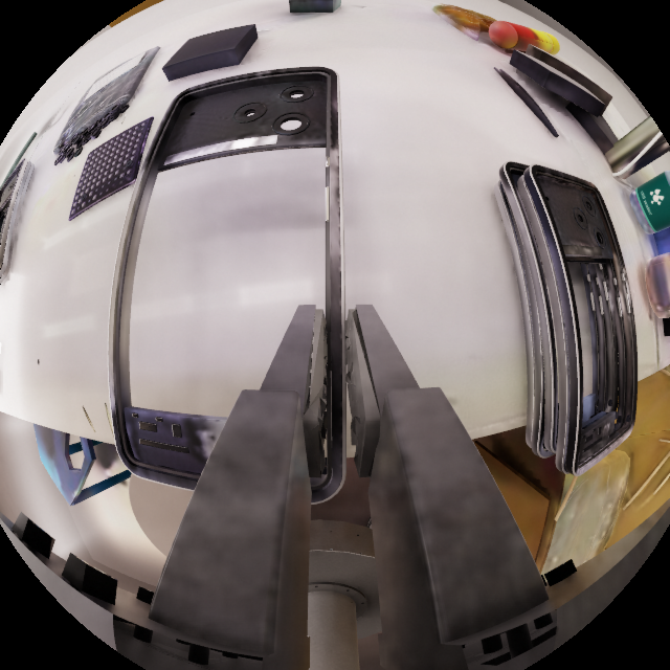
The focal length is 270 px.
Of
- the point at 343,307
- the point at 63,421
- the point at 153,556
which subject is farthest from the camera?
the point at 153,556

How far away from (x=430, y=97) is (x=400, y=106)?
1.38 inches

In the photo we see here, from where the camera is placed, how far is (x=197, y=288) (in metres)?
0.12

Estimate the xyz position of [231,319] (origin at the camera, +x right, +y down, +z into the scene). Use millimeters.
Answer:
(-51, -7, 124)

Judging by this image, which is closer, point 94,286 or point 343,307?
point 343,307

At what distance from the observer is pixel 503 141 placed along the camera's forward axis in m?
0.14

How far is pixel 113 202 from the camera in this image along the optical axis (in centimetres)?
12.8

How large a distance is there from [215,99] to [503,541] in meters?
0.16

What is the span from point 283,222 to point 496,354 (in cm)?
13.4

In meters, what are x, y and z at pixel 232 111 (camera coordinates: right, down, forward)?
(-0.044, -0.096, 0.079)

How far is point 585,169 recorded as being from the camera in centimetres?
14.2

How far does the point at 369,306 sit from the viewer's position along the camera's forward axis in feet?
0.22

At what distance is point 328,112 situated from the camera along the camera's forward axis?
0.244ft

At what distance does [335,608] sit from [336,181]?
82.0 centimetres

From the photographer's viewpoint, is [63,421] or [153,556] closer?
[63,421]

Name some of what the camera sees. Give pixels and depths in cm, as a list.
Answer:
- blue stool (60, 456): 41.0 cm
- black grid tray (106, 168): 12.7 cm

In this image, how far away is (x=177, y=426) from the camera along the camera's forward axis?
0.224 ft

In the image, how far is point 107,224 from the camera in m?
0.13
